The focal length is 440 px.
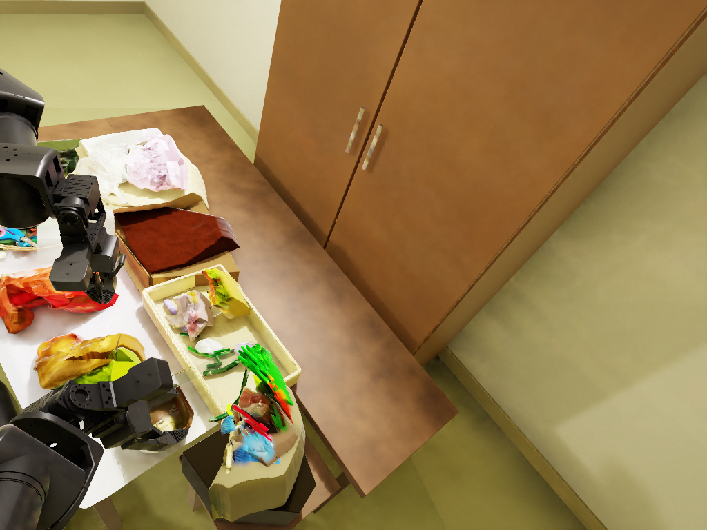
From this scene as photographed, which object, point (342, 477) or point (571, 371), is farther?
point (571, 371)

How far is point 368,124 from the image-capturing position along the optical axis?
1238mm

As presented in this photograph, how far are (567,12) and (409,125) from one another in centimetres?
43.1

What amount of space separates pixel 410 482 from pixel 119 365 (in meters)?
1.164

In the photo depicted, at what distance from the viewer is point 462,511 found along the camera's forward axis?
1630 mm

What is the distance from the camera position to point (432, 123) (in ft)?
3.531

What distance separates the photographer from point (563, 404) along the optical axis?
162.9 cm

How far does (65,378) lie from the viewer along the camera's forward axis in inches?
35.53

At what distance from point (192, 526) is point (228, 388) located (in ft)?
2.002

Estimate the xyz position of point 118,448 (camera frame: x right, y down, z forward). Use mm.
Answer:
(-495, 386, 925)

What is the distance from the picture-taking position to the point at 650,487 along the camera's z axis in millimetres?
1482

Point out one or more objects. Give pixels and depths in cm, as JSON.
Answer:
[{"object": "beige basket", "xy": [275, 419], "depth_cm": 86.7}, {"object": "crumpled lilac cloth", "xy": [163, 172], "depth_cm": 117.3}]

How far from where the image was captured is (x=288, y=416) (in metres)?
0.901

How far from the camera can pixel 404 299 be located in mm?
1382

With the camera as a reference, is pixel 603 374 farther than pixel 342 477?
Yes

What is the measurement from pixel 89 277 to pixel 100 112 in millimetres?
2078

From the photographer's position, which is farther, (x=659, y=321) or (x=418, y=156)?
(x=659, y=321)

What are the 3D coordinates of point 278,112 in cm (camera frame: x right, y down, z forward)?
(-26.2, -53.6, 153.9)
